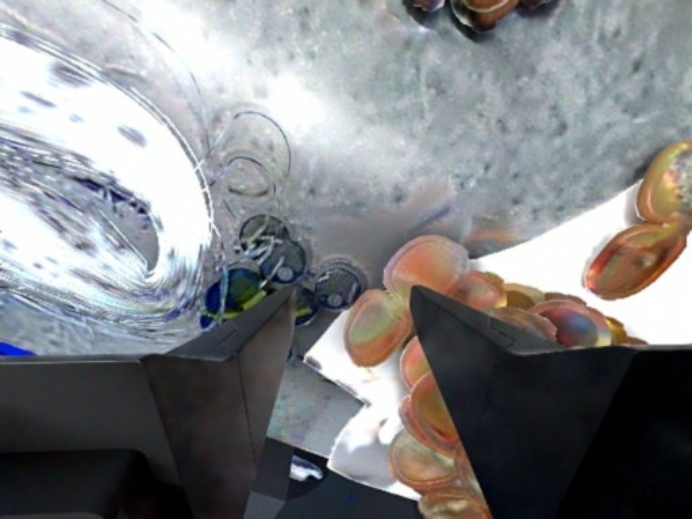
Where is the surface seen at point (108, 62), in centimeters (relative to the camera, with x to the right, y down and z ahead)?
(-12.9, -10.7, 14.4)

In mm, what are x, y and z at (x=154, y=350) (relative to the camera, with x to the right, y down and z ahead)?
(-145, 69, 200)

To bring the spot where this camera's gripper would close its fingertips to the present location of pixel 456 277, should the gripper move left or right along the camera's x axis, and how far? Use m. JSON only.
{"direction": "right", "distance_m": 0.063}

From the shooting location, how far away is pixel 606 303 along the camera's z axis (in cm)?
19.7

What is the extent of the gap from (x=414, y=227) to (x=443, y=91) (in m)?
0.081

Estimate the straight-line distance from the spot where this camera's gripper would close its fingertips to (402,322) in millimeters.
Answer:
69

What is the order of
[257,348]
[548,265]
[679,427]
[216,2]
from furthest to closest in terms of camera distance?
[548,265], [216,2], [257,348], [679,427]

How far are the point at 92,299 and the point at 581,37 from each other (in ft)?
1.108

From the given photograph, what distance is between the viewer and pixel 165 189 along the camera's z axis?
0.517ft

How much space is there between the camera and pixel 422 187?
0.169m

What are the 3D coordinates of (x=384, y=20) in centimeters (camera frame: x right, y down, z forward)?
(2.1, -12.8, 14.2)

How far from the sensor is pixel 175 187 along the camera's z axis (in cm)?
15.6

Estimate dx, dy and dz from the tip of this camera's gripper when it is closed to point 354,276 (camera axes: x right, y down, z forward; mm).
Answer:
(3, -4, 75)

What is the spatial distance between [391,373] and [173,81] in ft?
0.789

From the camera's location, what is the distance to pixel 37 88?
0.139m

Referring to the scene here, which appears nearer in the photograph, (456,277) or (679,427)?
(679,427)

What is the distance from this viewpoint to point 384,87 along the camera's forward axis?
15.1 centimetres

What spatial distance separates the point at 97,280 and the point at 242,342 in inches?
7.06

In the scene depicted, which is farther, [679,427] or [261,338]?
[261,338]

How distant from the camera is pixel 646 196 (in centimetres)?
15.7

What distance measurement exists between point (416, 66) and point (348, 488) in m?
1.720

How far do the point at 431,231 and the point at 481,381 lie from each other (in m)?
0.127

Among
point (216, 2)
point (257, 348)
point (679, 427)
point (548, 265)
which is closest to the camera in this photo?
point (679, 427)

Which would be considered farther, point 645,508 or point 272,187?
point 272,187

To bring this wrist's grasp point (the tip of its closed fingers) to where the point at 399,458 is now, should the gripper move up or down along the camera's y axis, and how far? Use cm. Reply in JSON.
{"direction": "down", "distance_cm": 13.8}

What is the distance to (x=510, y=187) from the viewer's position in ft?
0.560

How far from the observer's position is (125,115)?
0.473ft
